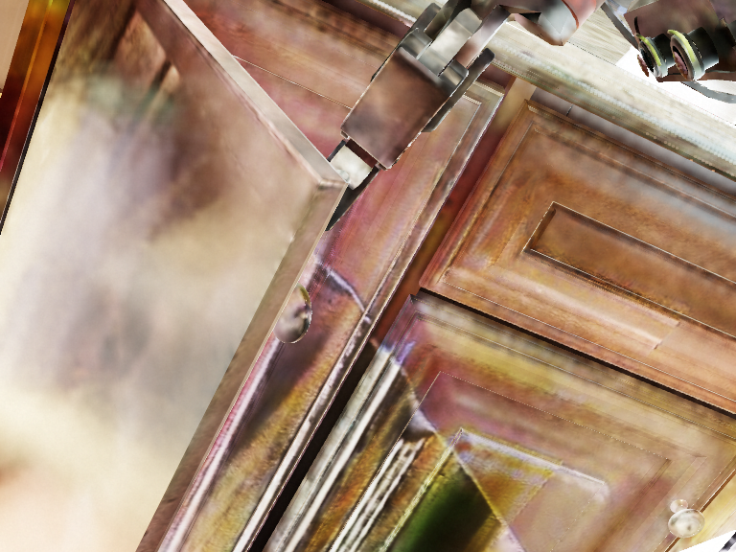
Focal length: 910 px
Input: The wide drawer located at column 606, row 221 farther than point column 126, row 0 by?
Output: about 6.3 in
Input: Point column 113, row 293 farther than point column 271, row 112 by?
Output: about 3.7 in
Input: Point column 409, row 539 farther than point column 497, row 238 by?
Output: about 6.1 in
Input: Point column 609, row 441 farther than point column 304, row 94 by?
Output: about 6.2 in
